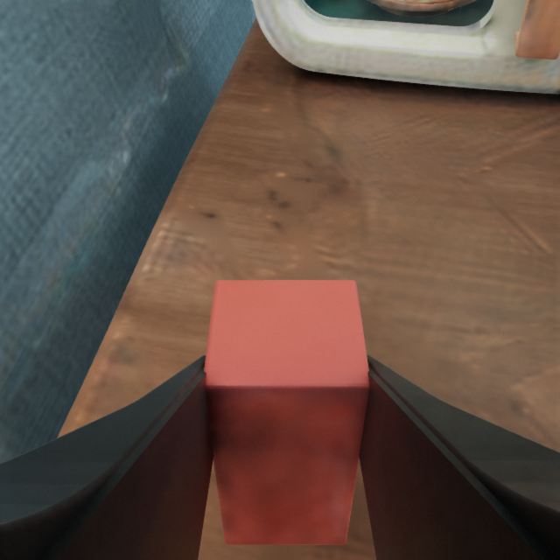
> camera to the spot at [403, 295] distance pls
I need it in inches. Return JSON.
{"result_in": 9.1}
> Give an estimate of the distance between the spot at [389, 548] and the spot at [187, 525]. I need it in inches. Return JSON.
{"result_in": 1.2}
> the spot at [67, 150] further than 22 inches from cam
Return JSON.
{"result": false}
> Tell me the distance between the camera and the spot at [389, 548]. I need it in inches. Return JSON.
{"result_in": 3.5}
